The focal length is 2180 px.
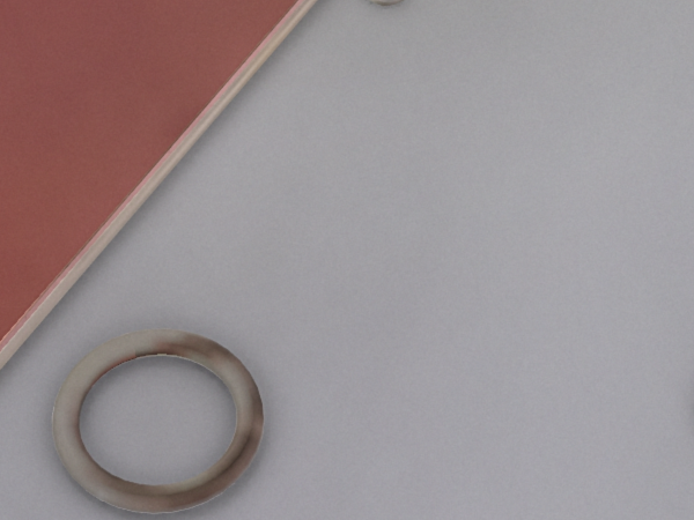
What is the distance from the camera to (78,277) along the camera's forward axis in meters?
0.806

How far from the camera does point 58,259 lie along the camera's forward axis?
31.37 inches

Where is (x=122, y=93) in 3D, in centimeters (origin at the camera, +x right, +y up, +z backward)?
(-8.7, 6.5, -84.0)

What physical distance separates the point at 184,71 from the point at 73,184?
68 millimetres

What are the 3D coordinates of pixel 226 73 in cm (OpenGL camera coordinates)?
(-4.7, 7.3, -84.8)

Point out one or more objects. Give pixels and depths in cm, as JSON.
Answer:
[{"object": "ring", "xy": [126, 495], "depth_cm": 75.0}]

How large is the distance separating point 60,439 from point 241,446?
0.063 metres

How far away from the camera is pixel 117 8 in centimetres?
86.3

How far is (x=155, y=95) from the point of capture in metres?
0.841

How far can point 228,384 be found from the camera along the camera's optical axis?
2.558 ft

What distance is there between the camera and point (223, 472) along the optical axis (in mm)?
757

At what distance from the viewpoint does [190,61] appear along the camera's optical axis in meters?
0.850

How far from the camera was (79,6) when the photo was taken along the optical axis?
2.829ft
